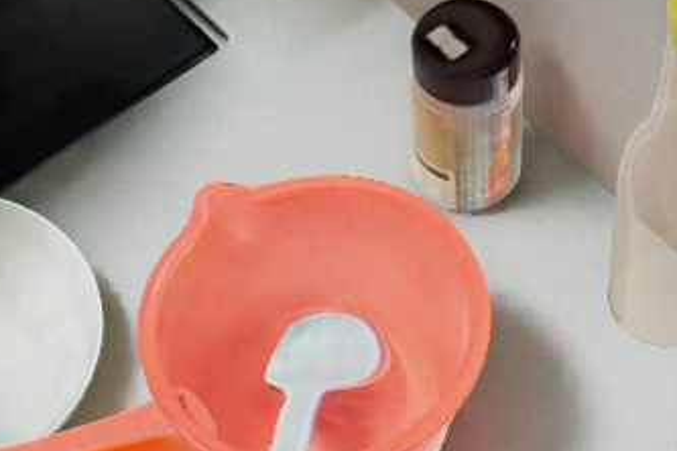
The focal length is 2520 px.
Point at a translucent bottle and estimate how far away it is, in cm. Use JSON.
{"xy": [667, 252], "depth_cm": 123.3}
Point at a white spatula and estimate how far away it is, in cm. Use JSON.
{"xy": [310, 374], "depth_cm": 126.6}
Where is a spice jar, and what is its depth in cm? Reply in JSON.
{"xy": [460, 151], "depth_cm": 130.8}
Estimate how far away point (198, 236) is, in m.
1.23
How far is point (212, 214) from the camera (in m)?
1.25
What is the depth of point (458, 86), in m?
1.27
